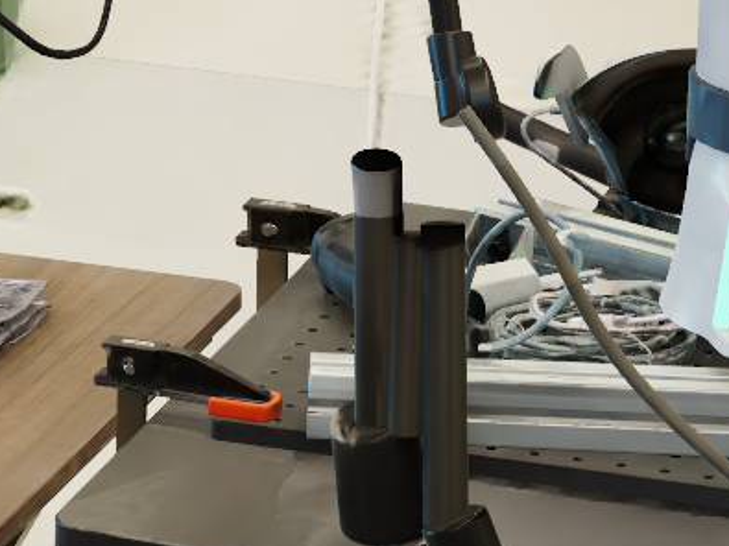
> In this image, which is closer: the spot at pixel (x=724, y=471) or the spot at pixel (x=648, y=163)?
spot at pixel (x=724, y=471)
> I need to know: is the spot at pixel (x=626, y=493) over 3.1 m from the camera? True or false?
true
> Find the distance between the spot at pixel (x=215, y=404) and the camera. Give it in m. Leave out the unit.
4.05
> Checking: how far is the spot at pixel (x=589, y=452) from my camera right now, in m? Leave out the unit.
4.02
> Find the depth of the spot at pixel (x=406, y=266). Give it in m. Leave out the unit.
3.82
